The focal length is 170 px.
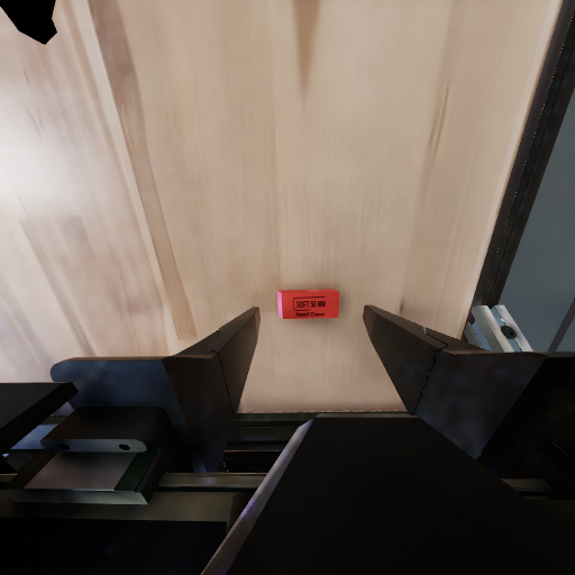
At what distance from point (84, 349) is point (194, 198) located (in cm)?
16.4

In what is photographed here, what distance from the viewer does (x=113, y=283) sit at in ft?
0.428

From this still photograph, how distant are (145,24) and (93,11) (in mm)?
25

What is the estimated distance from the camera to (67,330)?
14.4cm

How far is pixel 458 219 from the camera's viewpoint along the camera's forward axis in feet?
0.366

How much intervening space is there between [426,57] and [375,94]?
2.7 cm

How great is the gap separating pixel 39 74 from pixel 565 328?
6.629 ft

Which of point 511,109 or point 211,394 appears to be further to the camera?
point 511,109

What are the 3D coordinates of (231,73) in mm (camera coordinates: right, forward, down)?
(-29, 93, -113)

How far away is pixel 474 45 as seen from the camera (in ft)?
0.286

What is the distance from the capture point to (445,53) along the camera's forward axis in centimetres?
8.8

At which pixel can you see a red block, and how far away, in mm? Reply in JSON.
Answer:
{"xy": [323, 308], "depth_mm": 124}

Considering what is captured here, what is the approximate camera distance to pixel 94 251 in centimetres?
12.3

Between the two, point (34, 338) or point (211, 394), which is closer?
point (211, 394)

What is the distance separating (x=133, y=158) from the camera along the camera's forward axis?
0.105 metres

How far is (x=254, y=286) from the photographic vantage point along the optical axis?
0.129m

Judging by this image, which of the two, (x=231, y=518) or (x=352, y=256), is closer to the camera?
(x=231, y=518)

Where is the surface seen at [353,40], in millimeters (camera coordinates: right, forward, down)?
(33, 88, -124)
